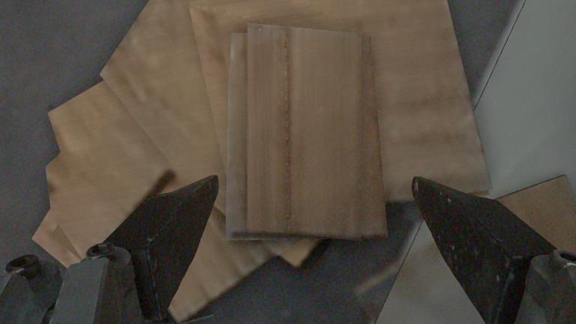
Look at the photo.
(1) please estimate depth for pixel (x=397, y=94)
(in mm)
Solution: 181 mm
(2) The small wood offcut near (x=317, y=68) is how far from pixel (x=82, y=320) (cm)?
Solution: 15.9 cm
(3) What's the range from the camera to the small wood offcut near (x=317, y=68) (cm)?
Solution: 17.8 cm
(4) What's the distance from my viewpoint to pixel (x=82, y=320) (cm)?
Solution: 4.3 cm
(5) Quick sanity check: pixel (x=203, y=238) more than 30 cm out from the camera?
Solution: No
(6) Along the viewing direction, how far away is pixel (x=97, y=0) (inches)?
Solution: 8.0 in
